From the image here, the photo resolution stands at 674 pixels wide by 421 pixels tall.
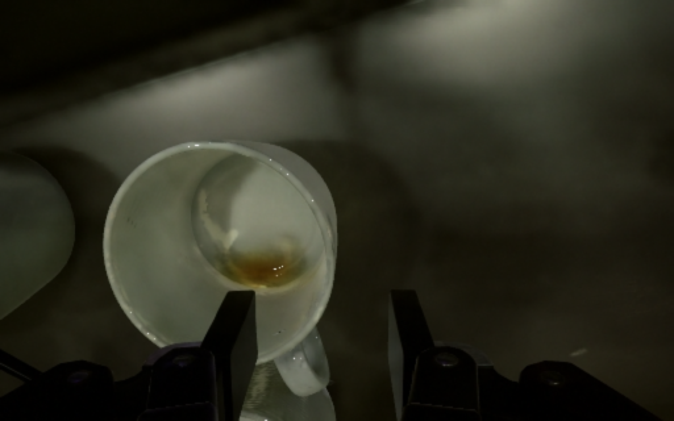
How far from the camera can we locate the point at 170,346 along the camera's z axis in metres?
0.12

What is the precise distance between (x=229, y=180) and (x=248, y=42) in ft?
0.21

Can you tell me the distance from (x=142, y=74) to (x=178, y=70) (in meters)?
0.02

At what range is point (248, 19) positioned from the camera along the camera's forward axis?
243 mm

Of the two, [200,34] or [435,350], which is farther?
[200,34]

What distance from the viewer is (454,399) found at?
0.303 feet

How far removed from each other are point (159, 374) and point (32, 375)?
15.3 cm

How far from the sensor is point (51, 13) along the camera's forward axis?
0.625 feet

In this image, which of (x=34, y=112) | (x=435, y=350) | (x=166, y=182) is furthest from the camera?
(x=34, y=112)

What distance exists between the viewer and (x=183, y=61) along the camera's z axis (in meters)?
0.26

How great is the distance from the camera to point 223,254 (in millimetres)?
271

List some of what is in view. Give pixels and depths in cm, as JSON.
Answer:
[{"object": "white cup", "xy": [202, 198], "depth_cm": 26.4}]

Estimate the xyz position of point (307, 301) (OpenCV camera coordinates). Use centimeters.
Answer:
(-1.3, 3.9, 23.0)

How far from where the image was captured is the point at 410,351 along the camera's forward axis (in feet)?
0.38

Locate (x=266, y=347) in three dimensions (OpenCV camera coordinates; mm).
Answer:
(-28, 55, 216)

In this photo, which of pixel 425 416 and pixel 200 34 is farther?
pixel 200 34

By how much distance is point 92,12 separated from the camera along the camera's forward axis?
19.8 cm

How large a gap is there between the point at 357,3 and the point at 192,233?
134mm
